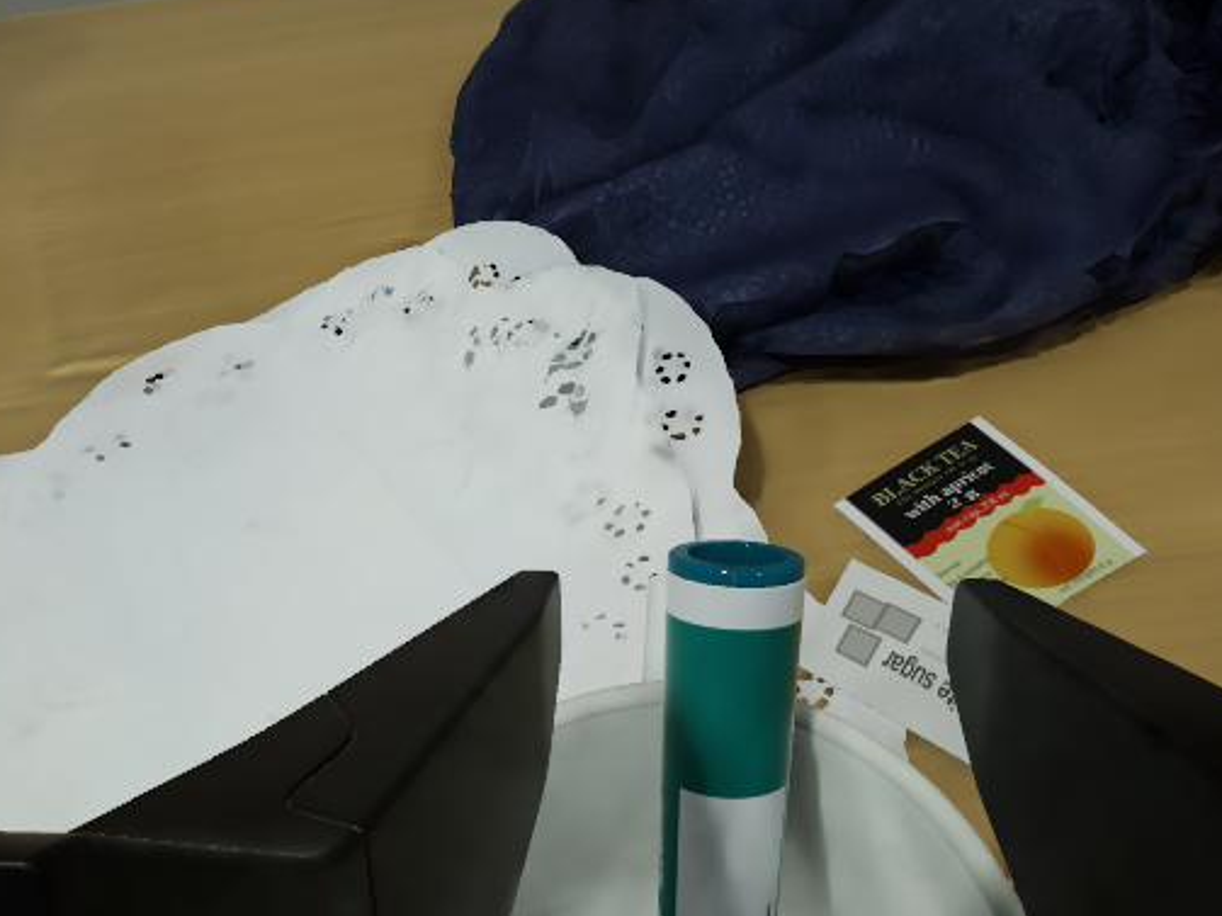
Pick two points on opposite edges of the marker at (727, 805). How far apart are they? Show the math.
Real size ≈ 1.8 cm
Endpoints: (661, 803), (786, 808)
Apparent size = √((786 - 661)² + (808 - 803)²) = 125 px
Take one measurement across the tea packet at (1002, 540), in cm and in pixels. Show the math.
Real size ≈ 6.3 cm
Endpoints: (907, 459), (1070, 597)
Apparent size = √((1070 - 907)² + (597 - 459)²) = 214 px
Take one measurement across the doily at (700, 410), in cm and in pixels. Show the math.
Real size ≈ 2.1 cm
Endpoints: (666, 423), (735, 398)
Apparent size = √((735 - 666)² + (423 - 398)²) = 73 px
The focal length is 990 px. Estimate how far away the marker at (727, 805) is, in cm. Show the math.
Distance = focal length · real size / apparent size = 990 · 1.8 / 125 = 14.3 cm
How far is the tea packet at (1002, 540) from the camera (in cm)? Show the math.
Distance = focal length · real size / apparent size = 990 · 6.3 / 214 = 29.1 cm
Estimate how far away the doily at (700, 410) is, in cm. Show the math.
Distance = focal length · real size / apparent size = 990 · 2.1 / 73 = 28.5 cm
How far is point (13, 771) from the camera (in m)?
0.240
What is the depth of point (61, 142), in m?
0.488
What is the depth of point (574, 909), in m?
0.184
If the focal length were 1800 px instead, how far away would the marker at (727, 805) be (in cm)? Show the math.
Distance = focal length · real size / apparent size = 1800 · 1.8 / 125 = 25.9 cm
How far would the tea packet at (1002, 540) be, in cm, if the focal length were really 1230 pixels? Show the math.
Distance = focal length · real size / apparent size = 1230 · 6.3 / 214 = 36.2 cm
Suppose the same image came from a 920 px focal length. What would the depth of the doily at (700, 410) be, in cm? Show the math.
Distance = focal length · real size / apparent size = 920 · 2.1 / 73 = 26.5 cm
